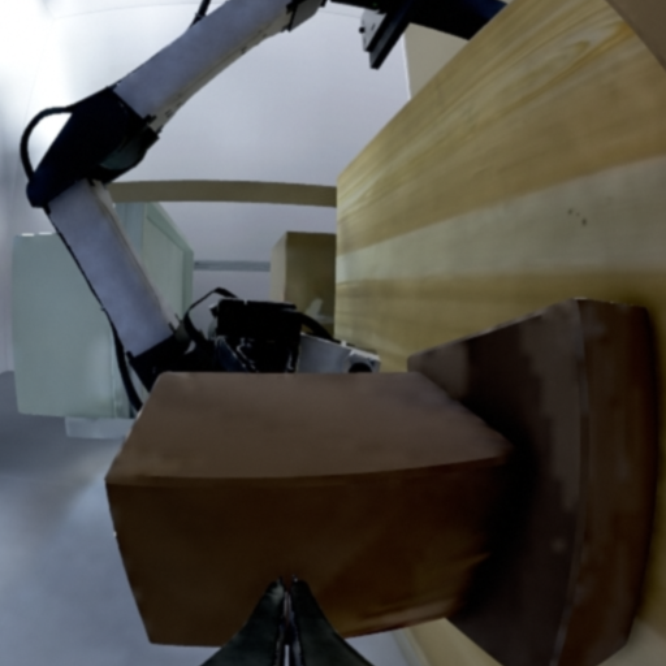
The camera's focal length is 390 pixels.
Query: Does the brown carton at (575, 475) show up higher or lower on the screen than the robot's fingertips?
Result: higher
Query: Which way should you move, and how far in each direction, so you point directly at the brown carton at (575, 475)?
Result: 10.2 cm right, 2.9 cm up
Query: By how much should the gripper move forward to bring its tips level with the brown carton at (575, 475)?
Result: 0.6 cm
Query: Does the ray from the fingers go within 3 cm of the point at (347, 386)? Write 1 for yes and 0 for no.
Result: 0
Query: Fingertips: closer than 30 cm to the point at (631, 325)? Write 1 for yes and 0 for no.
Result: 1
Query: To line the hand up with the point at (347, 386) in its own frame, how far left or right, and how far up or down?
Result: 3.3 cm right, 4.2 cm up
